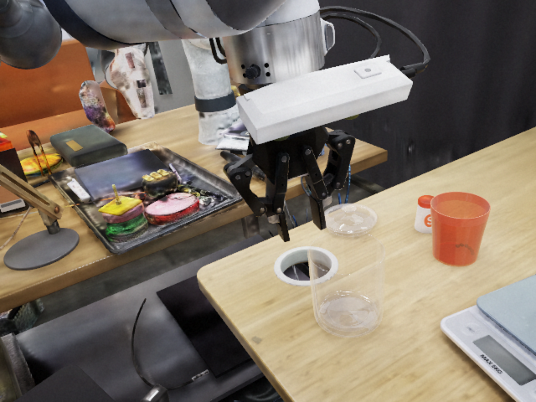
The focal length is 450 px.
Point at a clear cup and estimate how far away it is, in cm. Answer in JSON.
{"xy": [357, 280], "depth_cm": 48.5}
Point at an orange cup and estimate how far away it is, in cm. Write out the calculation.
Position in the image: (456, 239)
Endpoints: (460, 191), (460, 266)
Apparent size = 266 − 191 = 75 px
Real size ≈ 10.5 cm
Distance from the camera = focal length × real size ÷ apparent size = 450 × 10.5 ÷ 75 = 63.0 cm
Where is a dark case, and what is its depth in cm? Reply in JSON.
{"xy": [74, 152], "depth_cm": 133.1}
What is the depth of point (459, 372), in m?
0.475
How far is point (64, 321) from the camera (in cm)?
166.8
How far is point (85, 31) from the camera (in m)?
0.331
